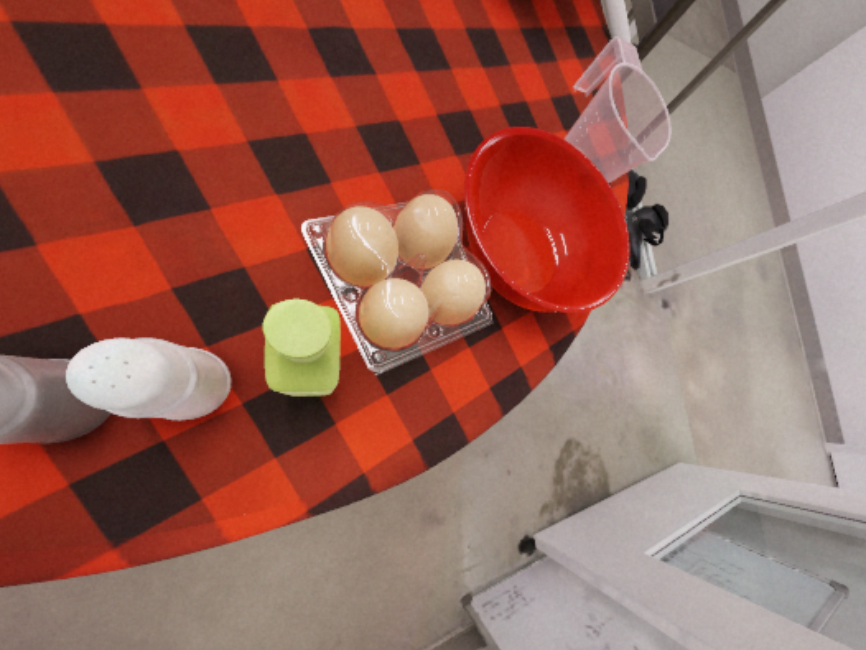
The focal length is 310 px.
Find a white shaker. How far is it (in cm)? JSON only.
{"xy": [142, 364], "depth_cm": 12.2}
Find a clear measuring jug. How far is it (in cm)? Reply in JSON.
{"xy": [621, 111], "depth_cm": 31.8}
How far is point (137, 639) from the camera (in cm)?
66.1
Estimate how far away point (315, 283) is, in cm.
22.0
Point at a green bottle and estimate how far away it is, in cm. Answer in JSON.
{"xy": [313, 334], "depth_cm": 10.8}
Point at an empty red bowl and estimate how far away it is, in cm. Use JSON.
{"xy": [578, 224], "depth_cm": 31.3}
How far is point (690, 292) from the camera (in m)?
1.765
